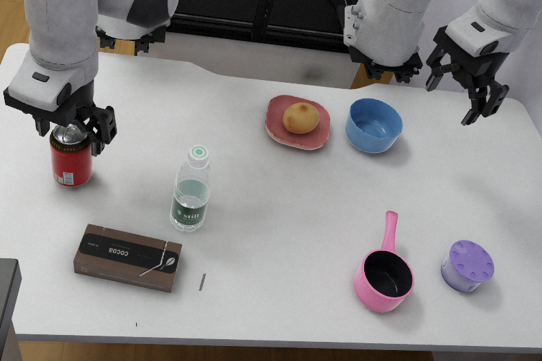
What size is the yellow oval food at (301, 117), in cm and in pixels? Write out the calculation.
Real size ≈ 7.2 cm
Opposite edges: (283, 117), (319, 117)
Size in pixels = 319 - 283 = 36 px
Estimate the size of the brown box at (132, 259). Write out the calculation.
Real size ≈ 15.0 cm
Opposite edges: (78, 247), (176, 269)
Size in pixels = √((176 - 78)² + (269 - 247)²) = 100 px
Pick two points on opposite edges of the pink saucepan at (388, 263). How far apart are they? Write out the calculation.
Real size ≈ 7.8 cm
Opposite edges: (367, 253), (413, 275)
Size in pixels = √((413 - 367)² + (275 - 253)²) = 51 px
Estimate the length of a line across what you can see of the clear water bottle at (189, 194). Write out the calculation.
Real size ≈ 5.6 cm
Opposite edges: (173, 192), (209, 197)
Size in pixels = √((209 - 173)² + (197 - 192)²) = 36 px
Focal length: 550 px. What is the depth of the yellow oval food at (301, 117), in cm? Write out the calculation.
Distance = focal length × real size / size in pixels = 550 × 7.2 / 36 = 110.0 cm
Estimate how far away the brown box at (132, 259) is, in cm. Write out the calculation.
Distance = focal length × real size / size in pixels = 550 × 15.0 / 100 = 82.5 cm
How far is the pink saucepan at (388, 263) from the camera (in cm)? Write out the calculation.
Distance = focal length × real size / size in pixels = 550 × 7.8 / 51 = 84.1 cm
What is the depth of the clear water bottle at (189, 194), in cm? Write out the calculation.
Distance = focal length × real size / size in pixels = 550 × 5.6 / 36 = 85.6 cm
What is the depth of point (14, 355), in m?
0.650
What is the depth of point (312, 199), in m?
1.015
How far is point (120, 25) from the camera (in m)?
1.134
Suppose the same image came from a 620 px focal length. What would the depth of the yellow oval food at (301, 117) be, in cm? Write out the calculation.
Distance = focal length × real size / size in pixels = 620 × 7.2 / 36 = 124.0 cm
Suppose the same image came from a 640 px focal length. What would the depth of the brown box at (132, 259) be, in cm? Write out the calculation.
Distance = focal length × real size / size in pixels = 640 × 15.0 / 100 = 96.0 cm
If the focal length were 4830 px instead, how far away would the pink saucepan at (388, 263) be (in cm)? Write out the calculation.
Distance = focal length × real size / size in pixels = 4830 × 7.8 / 51 = 738.7 cm
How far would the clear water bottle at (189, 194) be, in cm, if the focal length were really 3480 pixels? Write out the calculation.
Distance = focal length × real size / size in pixels = 3480 × 5.6 / 36 = 541.3 cm
